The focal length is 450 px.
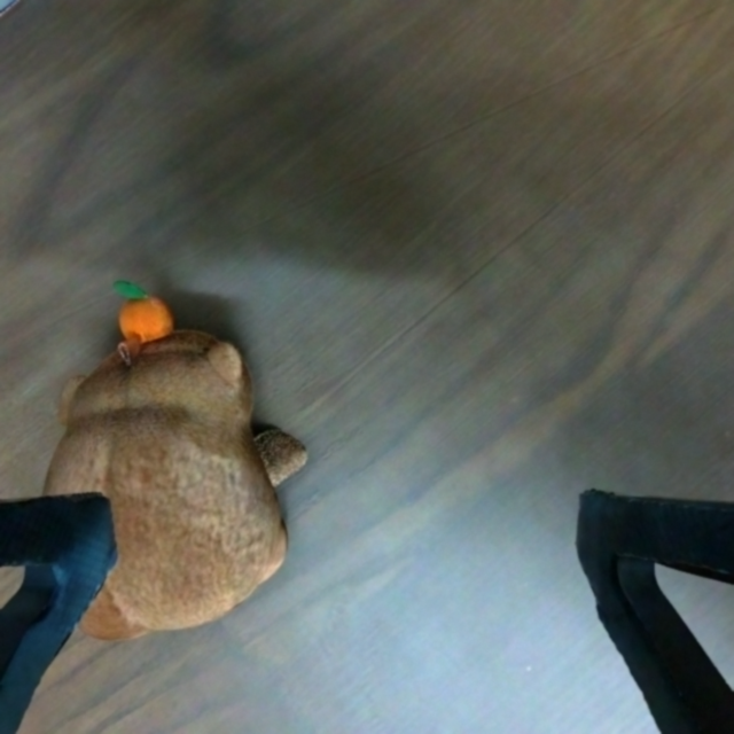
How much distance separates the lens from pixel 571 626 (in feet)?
0.676

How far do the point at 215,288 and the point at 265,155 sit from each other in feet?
0.234

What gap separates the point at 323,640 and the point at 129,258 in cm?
20.7

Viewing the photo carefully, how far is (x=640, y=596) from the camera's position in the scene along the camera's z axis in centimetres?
7.1

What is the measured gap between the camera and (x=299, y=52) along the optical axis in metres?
0.226

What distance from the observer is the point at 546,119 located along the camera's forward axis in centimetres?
22.0

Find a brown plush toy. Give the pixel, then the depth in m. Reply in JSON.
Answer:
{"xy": [169, 485], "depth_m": 0.140}

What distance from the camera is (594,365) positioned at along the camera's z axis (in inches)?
8.37

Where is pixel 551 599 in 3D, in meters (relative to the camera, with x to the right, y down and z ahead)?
(0.085, 0.107, 0.207)

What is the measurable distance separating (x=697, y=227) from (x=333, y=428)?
0.200 m

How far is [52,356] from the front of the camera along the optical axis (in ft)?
0.725

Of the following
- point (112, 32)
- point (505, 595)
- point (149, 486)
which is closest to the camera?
point (149, 486)

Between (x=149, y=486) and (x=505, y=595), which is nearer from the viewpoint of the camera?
(x=149, y=486)

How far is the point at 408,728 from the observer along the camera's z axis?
0.674ft

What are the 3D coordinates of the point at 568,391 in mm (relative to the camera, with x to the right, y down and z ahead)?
(95, 12, 212)

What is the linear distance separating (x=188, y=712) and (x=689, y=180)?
347 millimetres

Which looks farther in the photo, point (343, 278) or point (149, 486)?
point (343, 278)

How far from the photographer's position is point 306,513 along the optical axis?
0.698ft
